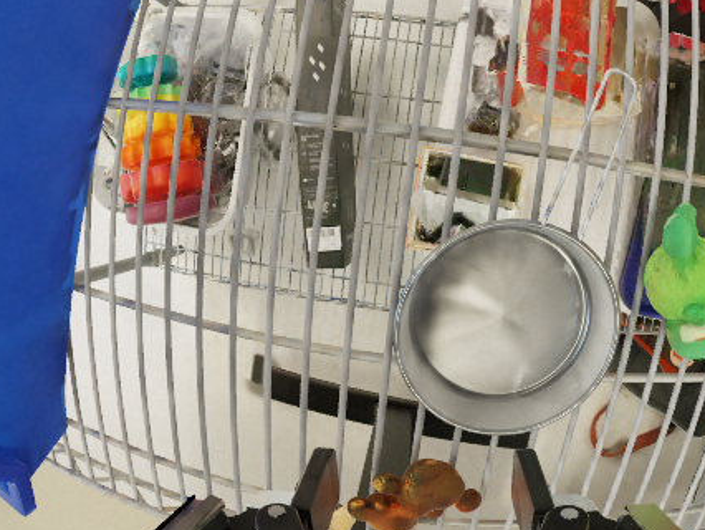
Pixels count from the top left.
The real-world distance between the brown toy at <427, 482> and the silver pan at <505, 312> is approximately nine centimetres.
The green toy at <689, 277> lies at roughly sixteen centimetres from the camera.
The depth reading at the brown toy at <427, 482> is twenty centimetres.
